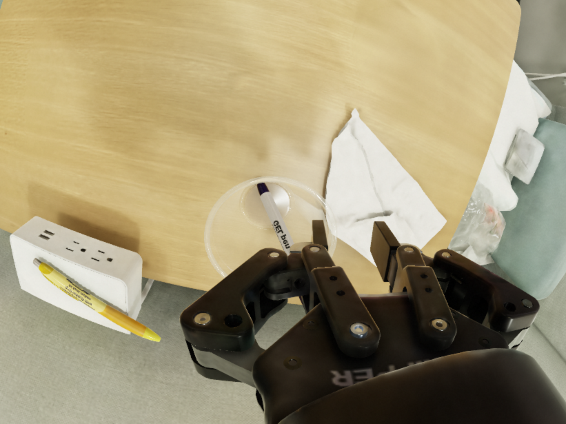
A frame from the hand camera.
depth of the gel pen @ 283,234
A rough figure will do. ~22 centimetres
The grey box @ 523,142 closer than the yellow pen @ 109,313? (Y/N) N
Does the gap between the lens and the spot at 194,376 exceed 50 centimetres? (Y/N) N
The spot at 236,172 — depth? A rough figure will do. ~25 centimetres
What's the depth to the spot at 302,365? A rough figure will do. ~7 centimetres
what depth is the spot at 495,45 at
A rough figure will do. ~21 centimetres
